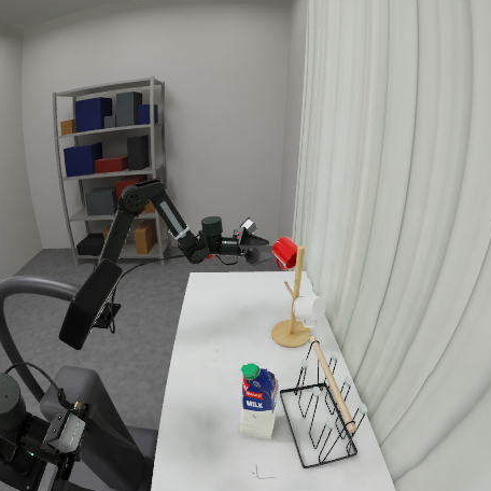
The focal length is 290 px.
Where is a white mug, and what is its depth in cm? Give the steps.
Pixel: (316, 306)
Opposite edges: (294, 311), (324, 311)
Size in the image = 324 - 294 = 30 px
True size ≈ 8.8 cm
Distance = focal length × true size / size in the image = 290 × 8.8 / 30 = 85.1 cm
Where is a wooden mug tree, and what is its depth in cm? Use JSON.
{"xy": [291, 337], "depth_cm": 90.0}
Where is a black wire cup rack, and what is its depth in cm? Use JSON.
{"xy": [349, 382], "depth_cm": 55.0}
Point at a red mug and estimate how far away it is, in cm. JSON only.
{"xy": [281, 250], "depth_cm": 81.3}
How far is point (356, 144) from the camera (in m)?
0.73
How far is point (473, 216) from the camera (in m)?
0.34
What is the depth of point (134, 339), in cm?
183.9
